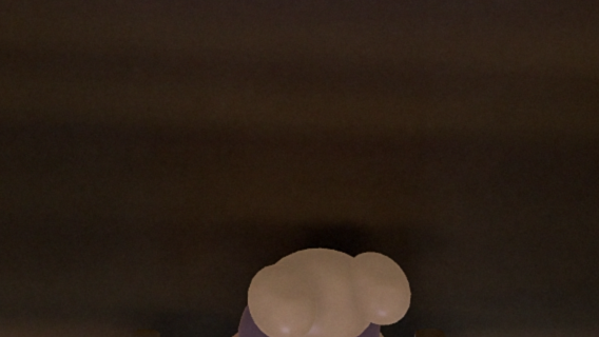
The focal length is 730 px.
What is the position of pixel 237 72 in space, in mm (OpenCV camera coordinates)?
(-6, -10, 74)

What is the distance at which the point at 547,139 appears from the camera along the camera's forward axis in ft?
0.262

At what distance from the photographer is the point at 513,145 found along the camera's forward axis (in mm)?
81

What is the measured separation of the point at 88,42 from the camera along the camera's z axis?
0.235ft

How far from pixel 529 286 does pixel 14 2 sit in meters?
0.073

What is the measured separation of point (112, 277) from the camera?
0.100 m

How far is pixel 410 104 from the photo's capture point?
7.7 centimetres

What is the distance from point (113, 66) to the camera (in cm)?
7.4

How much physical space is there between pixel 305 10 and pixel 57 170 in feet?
0.118

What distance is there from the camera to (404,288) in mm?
80

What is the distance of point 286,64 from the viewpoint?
7.3 centimetres

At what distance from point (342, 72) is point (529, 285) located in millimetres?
46

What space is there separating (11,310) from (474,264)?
6.5 cm

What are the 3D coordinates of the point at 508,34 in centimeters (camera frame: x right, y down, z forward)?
(2.0, -1.3, 7.0)

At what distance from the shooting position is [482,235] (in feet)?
0.303

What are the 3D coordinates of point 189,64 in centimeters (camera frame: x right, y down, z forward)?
(-1.1, -1.0, 7.3)
